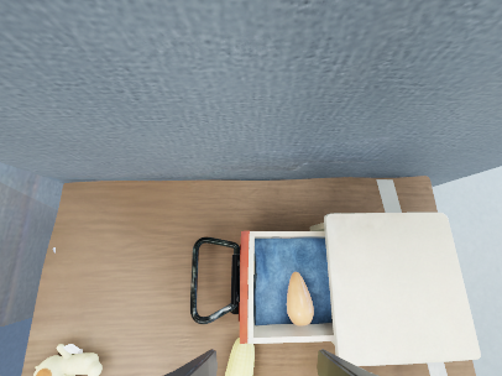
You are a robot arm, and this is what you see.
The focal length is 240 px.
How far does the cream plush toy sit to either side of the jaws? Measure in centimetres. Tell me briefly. Close to 24.5 cm left.
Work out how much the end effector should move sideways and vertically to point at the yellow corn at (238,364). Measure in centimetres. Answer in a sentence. Correction is 3.1 cm left and 18.6 cm down.
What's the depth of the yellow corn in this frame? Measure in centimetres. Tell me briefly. Somewhere near 28.8 cm.
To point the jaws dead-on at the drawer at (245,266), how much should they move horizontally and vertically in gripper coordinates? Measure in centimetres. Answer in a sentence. Move the gripper 2.0 cm left and 5.8 cm down.
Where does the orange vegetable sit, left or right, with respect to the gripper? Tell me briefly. Easy: right.
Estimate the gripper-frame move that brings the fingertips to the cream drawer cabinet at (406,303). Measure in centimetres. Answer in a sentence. The hand-frame displacement from the fingertips to the cream drawer cabinet at (406,303) is 15.2 cm right, 8.7 cm down and 12.6 cm forward.
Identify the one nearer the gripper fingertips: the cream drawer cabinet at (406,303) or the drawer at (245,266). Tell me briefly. the drawer
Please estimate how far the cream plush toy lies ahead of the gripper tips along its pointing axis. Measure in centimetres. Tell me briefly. About 12.8 cm.
